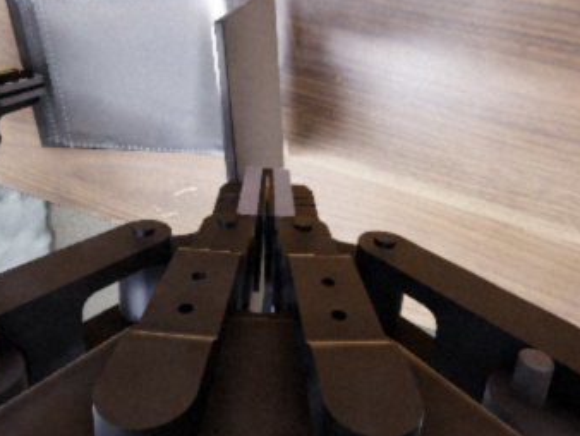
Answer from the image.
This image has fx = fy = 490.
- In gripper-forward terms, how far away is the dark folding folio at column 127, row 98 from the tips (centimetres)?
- roughly 21.0 cm
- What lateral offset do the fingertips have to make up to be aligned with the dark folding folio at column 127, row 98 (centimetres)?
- left: 10.3 cm
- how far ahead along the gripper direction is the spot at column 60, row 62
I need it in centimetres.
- roughly 22.3 cm
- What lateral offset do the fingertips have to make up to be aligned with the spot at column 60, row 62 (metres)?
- left: 0.153 m
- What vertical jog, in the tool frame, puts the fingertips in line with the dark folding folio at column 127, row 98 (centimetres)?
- down: 1.2 cm
